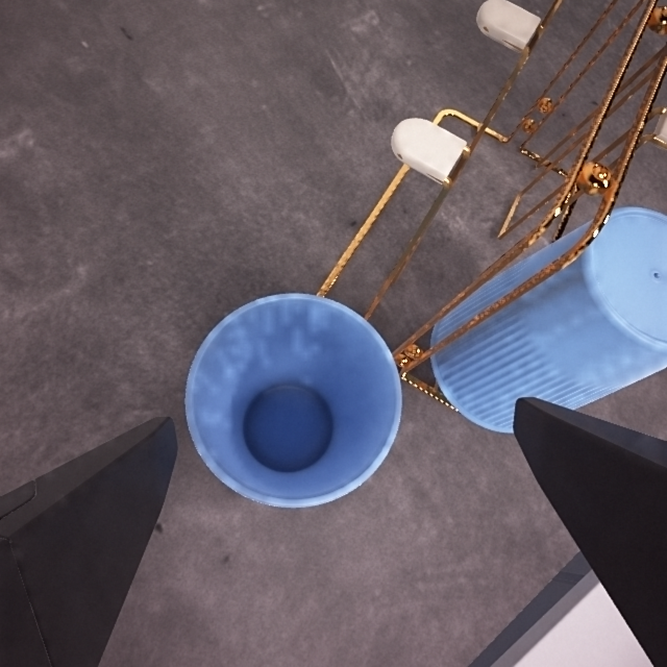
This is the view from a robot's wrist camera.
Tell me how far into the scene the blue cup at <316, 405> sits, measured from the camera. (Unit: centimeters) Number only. 27.0
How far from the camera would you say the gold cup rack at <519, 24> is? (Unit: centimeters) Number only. 19.3
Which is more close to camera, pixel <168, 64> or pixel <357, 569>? pixel <357, 569>
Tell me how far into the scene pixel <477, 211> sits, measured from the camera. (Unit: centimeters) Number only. 34.2
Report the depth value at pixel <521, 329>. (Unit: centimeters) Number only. 17.7
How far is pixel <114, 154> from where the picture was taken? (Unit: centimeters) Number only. 31.5
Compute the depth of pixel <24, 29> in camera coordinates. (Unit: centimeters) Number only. 34.2
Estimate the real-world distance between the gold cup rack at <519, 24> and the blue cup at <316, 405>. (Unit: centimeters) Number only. 22.1
